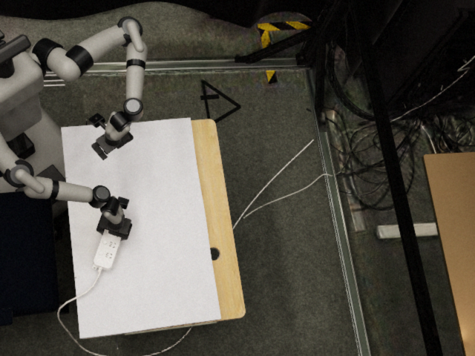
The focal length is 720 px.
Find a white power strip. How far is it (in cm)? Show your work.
Position in the image: (107, 249)
Endpoints: (98, 249), (116, 255)
Size in the image = √((116 − 98)² + (255 − 249)²) = 19 px
True size ≈ 7.0 cm
Distance = focal length × true size ÷ size in the image = 720 × 7.0 ÷ 19 = 265.3 cm
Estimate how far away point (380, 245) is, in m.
3.549
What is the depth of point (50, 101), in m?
3.515
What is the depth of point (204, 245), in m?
2.695
